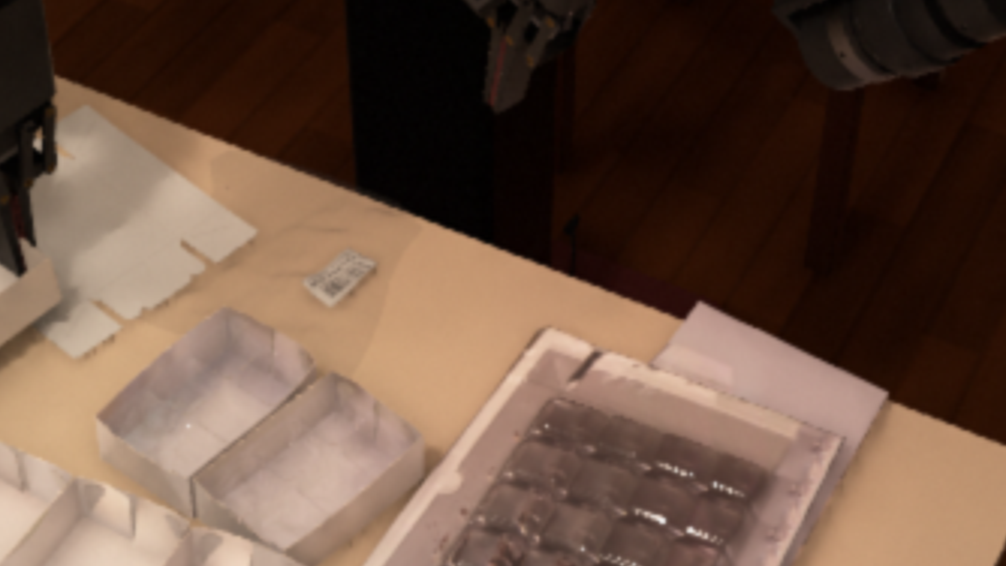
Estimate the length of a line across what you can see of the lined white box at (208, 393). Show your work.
Physical span ≈ 13.5 cm
Opposite edges: (133, 481), (268, 325)
Span in pixels = √((268 − 133)² + (481 − 325)²) = 206 px
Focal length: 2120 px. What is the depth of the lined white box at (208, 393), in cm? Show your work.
Distance = focal length × physical span / span in pixels = 2120 × 13.5 / 206 = 138.9 cm
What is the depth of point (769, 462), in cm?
138.1
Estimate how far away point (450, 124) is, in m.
2.000
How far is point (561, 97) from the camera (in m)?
2.573
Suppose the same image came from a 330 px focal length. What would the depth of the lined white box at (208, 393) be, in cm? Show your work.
Distance = focal length × physical span / span in pixels = 330 × 13.5 / 206 = 21.6 cm
